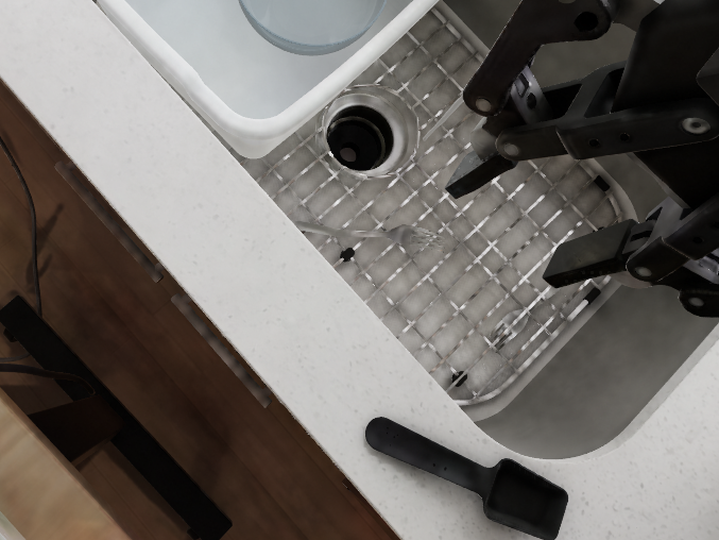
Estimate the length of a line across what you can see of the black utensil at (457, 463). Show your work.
True size ≈ 15.0 cm
Edges: (375, 417), (561, 523)
Size in pixels = √((561 − 375)² + (523 − 417)²) = 214 px
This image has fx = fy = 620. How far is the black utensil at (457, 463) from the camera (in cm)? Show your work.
Depth = focal length × true size ÷ size in pixels = 620 × 15.0 ÷ 214 = 43.5 cm
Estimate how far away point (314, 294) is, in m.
0.488
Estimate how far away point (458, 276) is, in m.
0.727
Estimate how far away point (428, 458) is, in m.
0.462
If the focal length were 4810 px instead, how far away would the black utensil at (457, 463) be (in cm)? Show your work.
Depth = focal length × true size ÷ size in pixels = 4810 × 15.0 ÷ 214 = 337.1 cm
